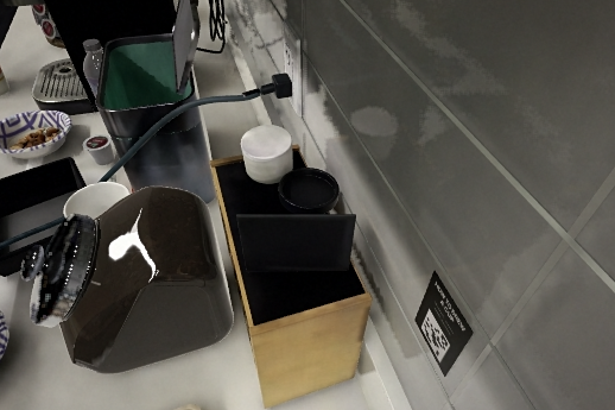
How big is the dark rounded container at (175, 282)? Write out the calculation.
Actual span ≈ 20.7 cm
Opposite edges: (115, 203), (160, 361)
Apparent span = √((160 − 115)² + (361 − 203)²) = 164 px
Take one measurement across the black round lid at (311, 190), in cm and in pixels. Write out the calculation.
Actual span ≈ 7.1 cm
Opposite edges: (279, 190), (339, 190)
Apparent span = 339 − 279 = 60 px
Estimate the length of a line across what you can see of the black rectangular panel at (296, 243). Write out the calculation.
Actual span ≈ 10.4 cm
Opposite edges: (241, 243), (352, 243)
Apparent span = 352 − 241 = 111 px
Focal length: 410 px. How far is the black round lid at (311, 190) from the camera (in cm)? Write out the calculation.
Depth = focal length × actual span / apparent span = 410 × 7.1 / 60 = 48.5 cm
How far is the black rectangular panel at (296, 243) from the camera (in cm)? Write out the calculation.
Depth = focal length × actual span / apparent span = 410 × 10.4 / 111 = 38.4 cm
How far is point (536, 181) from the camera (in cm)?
18.6
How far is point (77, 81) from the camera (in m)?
0.941
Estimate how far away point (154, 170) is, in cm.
65.4
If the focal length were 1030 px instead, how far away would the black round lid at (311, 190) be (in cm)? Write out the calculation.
Depth = focal length × actual span / apparent span = 1030 × 7.1 / 60 = 121.9 cm
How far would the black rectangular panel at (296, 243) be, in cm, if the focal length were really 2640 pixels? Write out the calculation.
Depth = focal length × actual span / apparent span = 2640 × 10.4 / 111 = 247.4 cm
